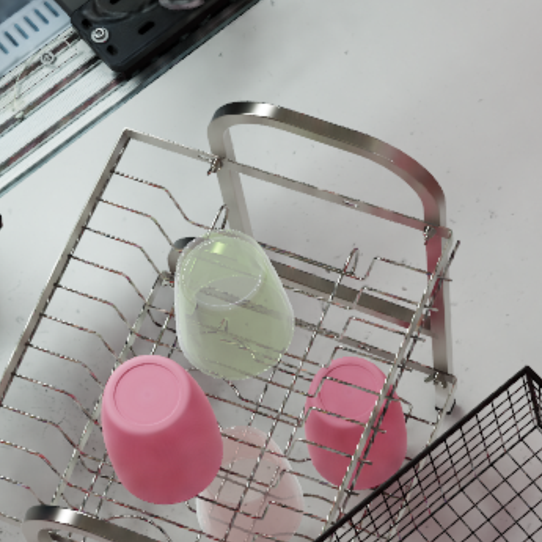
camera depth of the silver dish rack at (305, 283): 2.03 m
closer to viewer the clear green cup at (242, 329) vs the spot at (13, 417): the clear green cup at (242, 329)
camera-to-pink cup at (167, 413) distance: 1.74 m
